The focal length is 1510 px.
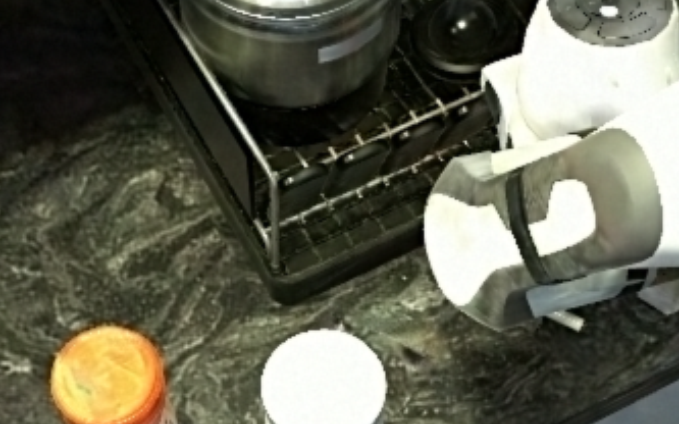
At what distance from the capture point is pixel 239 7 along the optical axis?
3.407 feet

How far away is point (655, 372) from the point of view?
3.777 feet

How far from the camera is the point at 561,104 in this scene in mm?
882

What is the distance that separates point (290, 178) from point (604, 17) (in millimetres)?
276

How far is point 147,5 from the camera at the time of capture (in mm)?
1155

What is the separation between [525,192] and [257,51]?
1.182ft

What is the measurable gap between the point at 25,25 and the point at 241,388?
40.2 cm

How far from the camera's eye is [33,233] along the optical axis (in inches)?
47.70

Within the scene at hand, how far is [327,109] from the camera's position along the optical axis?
1.136 m

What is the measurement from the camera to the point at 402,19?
4.279ft

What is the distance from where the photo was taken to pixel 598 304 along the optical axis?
1.180 meters

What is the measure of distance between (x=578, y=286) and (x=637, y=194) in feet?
0.593

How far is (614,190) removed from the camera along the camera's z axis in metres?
0.671

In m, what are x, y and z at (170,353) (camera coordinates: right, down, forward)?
(-0.130, 0.109, 1.157)

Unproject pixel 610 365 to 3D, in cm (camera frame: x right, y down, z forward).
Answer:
(20.4, 11.6, 115.4)

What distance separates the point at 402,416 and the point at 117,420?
26.5 cm

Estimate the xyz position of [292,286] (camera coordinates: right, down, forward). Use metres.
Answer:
(-0.036, 0.056, 1.146)
